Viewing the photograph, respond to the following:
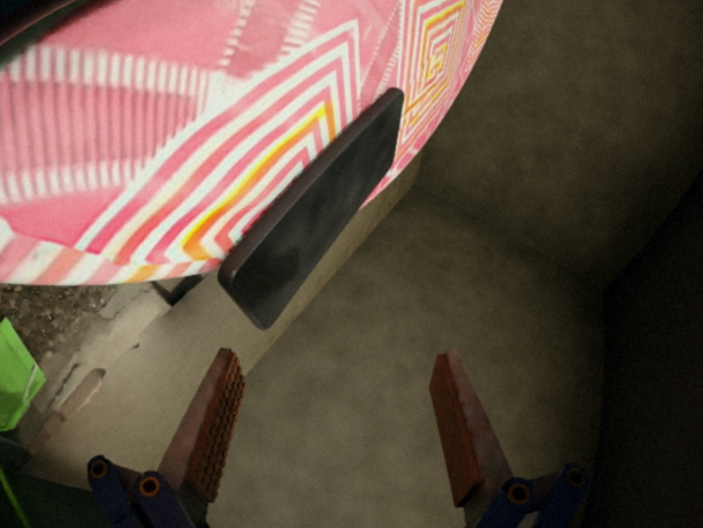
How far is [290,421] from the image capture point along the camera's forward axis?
5.806ft

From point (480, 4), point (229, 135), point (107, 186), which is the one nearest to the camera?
point (107, 186)

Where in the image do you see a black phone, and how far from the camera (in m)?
[308, 220], 0.160 m

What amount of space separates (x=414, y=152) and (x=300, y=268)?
8.59 inches

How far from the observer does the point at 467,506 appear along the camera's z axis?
74mm

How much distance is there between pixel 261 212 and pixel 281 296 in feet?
0.189

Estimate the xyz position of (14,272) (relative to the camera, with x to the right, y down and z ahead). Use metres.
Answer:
(-0.076, 0.001, 0.044)

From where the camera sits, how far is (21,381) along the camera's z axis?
0.503 meters

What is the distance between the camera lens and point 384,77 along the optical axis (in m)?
0.171

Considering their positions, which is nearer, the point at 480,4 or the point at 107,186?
the point at 107,186

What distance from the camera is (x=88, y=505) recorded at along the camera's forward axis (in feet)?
2.282

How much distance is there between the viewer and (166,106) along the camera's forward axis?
0.218ft

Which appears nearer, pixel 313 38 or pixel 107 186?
pixel 107 186

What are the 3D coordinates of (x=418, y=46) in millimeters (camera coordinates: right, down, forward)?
(47, -151, 188)

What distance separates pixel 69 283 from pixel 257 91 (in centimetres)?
8.1

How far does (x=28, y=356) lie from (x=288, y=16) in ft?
3.305

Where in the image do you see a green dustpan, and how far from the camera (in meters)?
[0, 373], 0.431 meters

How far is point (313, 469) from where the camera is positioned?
159.5 centimetres

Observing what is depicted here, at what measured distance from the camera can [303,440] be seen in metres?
1.707
